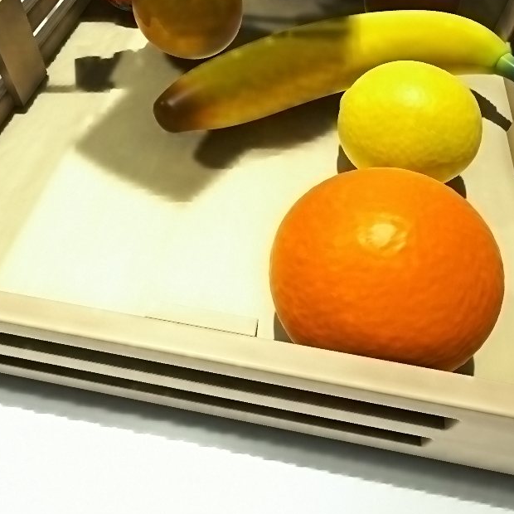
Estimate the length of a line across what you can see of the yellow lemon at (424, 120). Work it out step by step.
Actual size ≈ 5.7 cm
Opposite edges: (340, 107), (482, 130)
Size in the image = √((482 - 340)² + (130 - 107)²) = 144 px
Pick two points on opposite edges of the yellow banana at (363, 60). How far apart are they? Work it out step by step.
Actual size ≈ 16.4 cm
Opposite edges: (168, 87), (503, 42)
Size in the image = √((503 - 168)² + (87 - 42)²) = 338 px
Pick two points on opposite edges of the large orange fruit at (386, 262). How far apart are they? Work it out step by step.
Actual size ≈ 6.6 cm
Opposite edges: (272, 242), (504, 284)
Size in the image = √((504 - 272)² + (284 - 242)²) = 236 px
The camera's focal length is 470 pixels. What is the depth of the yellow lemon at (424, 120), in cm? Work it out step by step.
Distance = focal length · actual size / size in the image = 470 · 5.7 / 144 = 18.6 cm
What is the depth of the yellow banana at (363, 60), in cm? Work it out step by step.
Distance = focal length · actual size / size in the image = 470 · 16.4 / 338 = 22.8 cm
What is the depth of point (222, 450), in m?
0.157
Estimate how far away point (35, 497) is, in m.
0.148
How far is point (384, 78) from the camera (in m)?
0.189
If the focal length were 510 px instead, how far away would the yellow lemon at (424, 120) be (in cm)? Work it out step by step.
Distance = focal length · actual size / size in the image = 510 · 5.7 / 144 = 20.2 cm
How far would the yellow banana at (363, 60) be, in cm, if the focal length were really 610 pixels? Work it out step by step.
Distance = focal length · actual size / size in the image = 610 · 16.4 / 338 = 29.6 cm
